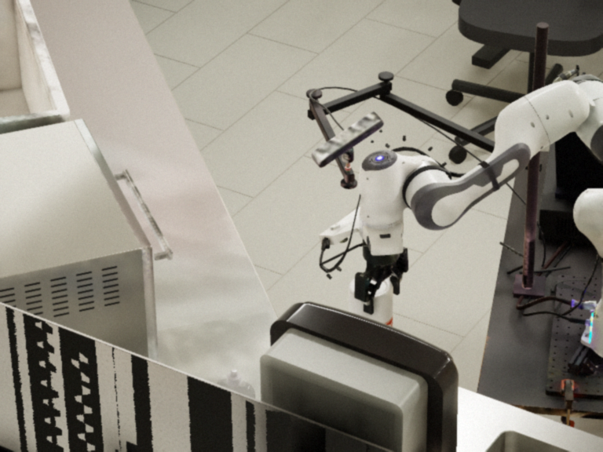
### the depth at the towel dispenser at (376, 399) in m? Tell me briefly.
About 3.55m.

### For this image, is the camera closer to pixel (447, 447) or not, when compared with pixel (524, 343)? Yes or no?
yes

### Estimate the extra distance from the camera to pixel (471, 354) compared with pixel (568, 395). In m, please. Tell me briefly.
Something like 1.37m.

### Estimate the camera's range to pixel (154, 160). In m, please. Tell me briefly.
Close to 5.24m.

### Check whether the distance from the camera to pixel (166, 248) exceeds 1.8m. Yes or no?
yes

### Depth estimate for pixel (68, 377), please. In m, please. Answer in a sentence.
It's 3.95m away.

